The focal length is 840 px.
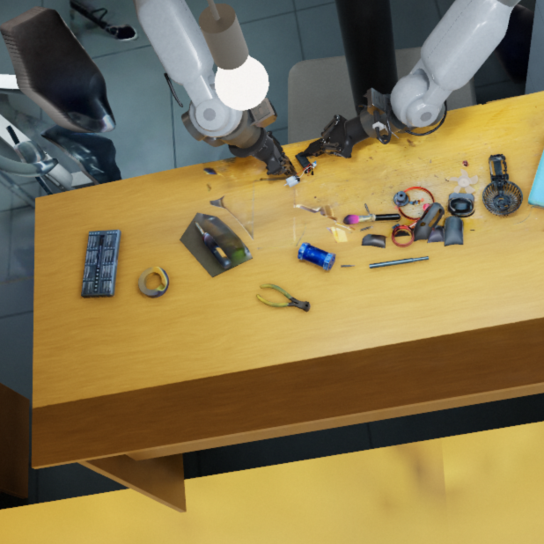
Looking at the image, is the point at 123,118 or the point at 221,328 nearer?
the point at 221,328

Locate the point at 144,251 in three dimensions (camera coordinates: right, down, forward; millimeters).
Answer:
(-269, -44, 1782)

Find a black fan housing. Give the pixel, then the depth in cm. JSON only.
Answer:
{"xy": [498, 183], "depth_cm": 166.8}

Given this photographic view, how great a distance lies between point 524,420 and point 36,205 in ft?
4.66

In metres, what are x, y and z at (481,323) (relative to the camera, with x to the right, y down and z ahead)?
(0.390, 0.095, 1.583)

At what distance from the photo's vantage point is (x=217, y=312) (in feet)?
5.56

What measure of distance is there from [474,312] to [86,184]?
1482mm

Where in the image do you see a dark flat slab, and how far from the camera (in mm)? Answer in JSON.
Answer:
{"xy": [214, 225], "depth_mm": 1769}

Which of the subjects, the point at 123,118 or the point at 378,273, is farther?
the point at 123,118

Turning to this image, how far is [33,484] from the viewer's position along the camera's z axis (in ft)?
8.39

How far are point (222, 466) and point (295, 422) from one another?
0.95 m

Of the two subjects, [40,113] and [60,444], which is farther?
[40,113]

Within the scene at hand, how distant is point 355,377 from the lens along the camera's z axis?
1590mm

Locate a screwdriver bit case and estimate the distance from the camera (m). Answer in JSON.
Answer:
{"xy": [94, 281], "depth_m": 1.758}

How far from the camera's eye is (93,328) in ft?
5.69

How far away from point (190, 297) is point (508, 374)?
0.63 meters

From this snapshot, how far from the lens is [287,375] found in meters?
1.62

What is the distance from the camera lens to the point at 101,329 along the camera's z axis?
5.676 ft

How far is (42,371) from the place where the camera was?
67.69 inches

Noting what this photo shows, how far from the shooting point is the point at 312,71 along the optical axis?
8.626 feet
